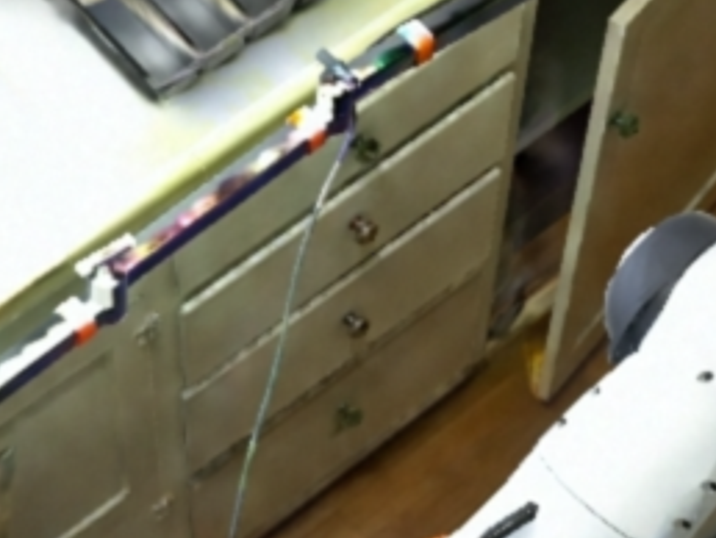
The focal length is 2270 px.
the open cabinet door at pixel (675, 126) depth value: 273 cm.
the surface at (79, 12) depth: 215 cm.
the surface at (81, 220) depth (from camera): 203 cm.
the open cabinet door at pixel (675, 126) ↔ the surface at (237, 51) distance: 77 cm.
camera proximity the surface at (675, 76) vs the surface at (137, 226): The surface at (137, 226).
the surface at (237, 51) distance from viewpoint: 214 cm.
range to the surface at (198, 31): 215 cm.
